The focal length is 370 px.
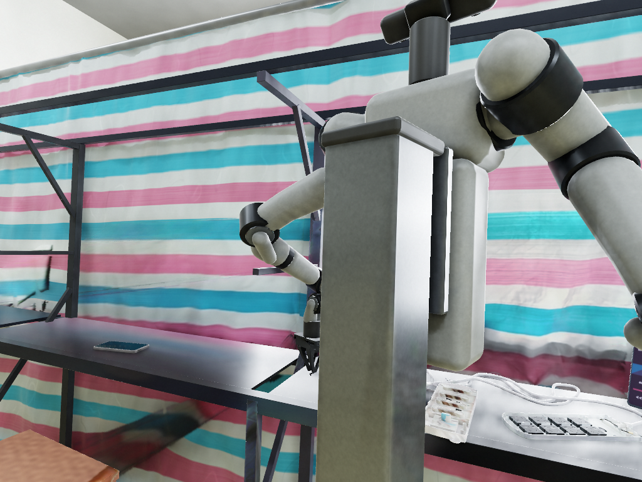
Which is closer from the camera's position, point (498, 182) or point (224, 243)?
point (498, 182)

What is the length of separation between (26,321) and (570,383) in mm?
2025

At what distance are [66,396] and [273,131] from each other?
4.894ft

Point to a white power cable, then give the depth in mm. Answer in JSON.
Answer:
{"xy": [469, 383], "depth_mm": 974}

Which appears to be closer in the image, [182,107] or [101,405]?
[182,107]

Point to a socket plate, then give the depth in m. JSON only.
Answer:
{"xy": [571, 424], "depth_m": 0.779}

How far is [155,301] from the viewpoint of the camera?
60.26 inches

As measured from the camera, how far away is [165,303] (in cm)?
150.8

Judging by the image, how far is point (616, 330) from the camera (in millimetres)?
958

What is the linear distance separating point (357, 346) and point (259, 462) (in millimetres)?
665

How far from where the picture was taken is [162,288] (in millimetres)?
1509

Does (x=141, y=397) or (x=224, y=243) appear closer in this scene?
(x=224, y=243)

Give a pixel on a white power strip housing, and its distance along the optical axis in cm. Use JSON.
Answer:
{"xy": [445, 417], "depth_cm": 76.4}

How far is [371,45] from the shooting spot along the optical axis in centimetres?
78.6

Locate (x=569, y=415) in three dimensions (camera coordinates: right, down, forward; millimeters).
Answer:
(551, 386, 822)

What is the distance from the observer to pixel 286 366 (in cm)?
112.3

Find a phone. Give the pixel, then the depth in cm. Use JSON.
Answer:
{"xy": [132, 346], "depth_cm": 123.6}

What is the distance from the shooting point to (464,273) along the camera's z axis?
0.49 meters

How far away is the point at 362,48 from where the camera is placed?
2.604 feet

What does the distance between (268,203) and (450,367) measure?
47.9cm

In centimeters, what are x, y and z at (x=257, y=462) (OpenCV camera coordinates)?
(-15.3, 53.4, 89.3)
